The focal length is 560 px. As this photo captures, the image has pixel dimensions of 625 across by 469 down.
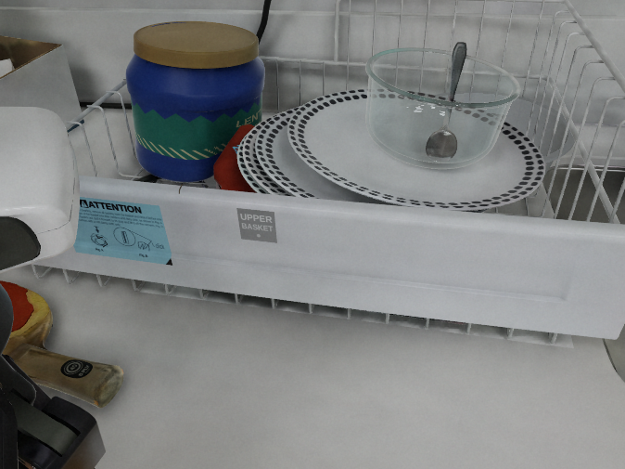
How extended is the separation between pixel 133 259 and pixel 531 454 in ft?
1.162

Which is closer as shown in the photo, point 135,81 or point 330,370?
point 330,370

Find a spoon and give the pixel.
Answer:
(455,75)

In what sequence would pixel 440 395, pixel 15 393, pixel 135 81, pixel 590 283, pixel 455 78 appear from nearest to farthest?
pixel 15 393
pixel 590 283
pixel 440 395
pixel 455 78
pixel 135 81

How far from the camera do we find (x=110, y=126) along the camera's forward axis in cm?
85.4

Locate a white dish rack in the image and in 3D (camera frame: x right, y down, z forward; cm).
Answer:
(558, 260), at (17.6, 1.9, 40.7)

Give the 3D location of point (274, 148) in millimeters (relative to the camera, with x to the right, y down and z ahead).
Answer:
(-39, -91, 592)

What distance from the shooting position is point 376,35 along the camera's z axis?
796 mm

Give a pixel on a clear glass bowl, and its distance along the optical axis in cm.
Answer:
(416, 124), 52.6 cm

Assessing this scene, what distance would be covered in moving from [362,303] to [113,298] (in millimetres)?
246

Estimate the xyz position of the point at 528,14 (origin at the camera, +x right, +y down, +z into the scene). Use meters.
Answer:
(0.293, -0.298, 0.768)

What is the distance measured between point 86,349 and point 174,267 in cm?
10.6

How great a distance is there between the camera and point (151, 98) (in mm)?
640

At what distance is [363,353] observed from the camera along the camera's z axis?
1.590 feet

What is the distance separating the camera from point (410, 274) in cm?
44.2

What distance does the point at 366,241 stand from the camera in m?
0.430

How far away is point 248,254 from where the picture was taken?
0.465 meters

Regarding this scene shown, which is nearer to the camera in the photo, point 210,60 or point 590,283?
point 590,283

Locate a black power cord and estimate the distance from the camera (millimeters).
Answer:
[261, 29], 782 millimeters

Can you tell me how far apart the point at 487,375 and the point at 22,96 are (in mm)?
662

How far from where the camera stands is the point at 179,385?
459mm
